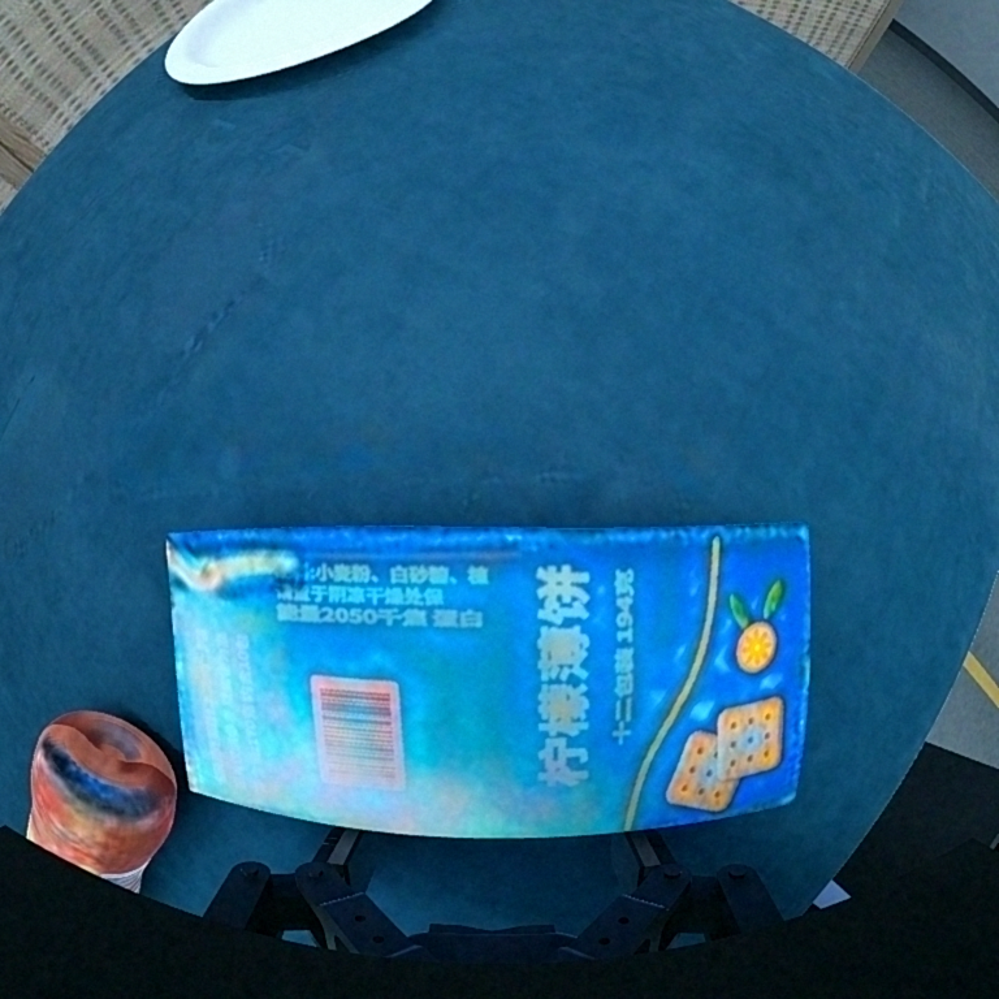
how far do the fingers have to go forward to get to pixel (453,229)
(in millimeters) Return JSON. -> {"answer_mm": 13}
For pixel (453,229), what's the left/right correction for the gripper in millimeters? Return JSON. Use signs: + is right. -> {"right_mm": -18}
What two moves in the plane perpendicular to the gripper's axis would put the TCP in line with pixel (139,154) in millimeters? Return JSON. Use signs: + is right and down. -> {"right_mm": -226, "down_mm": -345}
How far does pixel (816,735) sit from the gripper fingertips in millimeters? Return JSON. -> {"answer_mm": 141}
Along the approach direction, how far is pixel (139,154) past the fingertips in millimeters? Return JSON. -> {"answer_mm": 13}
